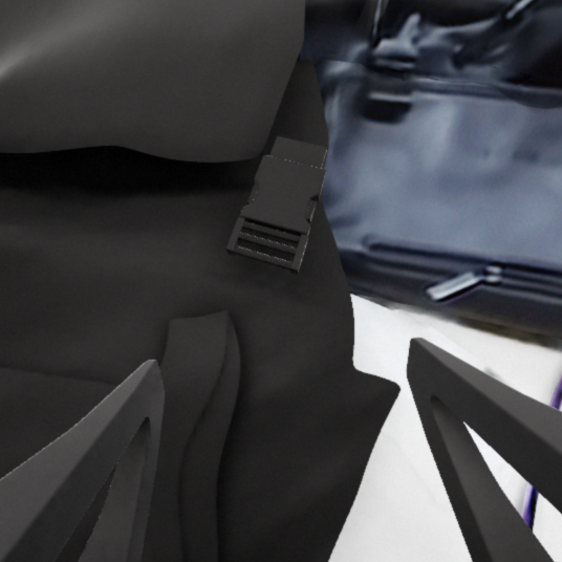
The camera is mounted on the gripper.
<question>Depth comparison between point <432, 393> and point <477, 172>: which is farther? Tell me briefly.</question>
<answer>Looks like point <477, 172>.</answer>
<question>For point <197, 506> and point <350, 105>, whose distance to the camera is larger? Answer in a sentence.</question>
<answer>Point <350, 105> is more distant.</answer>
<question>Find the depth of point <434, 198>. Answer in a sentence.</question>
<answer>The camera is 24.1 cm from point <434, 198>.</answer>
